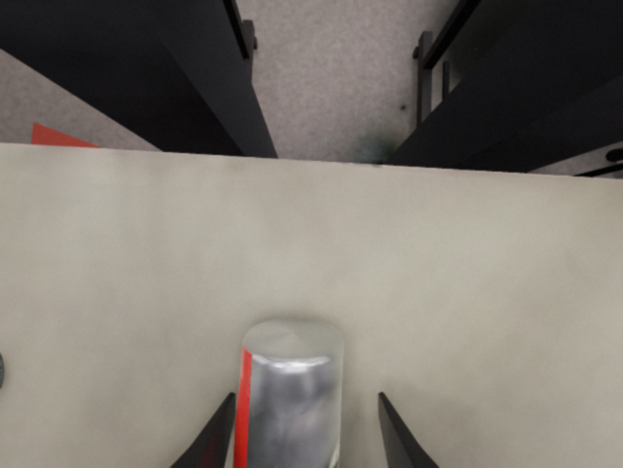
<question>Tool tip moves 3 cm along its heading. Still short of pixel (591, 57) afterwards?</question>
<answer>yep</answer>
<question>Distance of pixel (96, 369) from the gripper fingertips?</question>
<answer>13.0 cm</answer>
<question>to get to pixel (76, 345), which way does the gripper go and how far on each axis</question>
<answer>left: 14.2 cm / up: 2.0 cm / forward: 1.8 cm</answer>
<question>What's the planar correction from the current tool axis to pixel (591, 57)?</question>
<answer>right: 25.1 cm / up: 24.5 cm</answer>
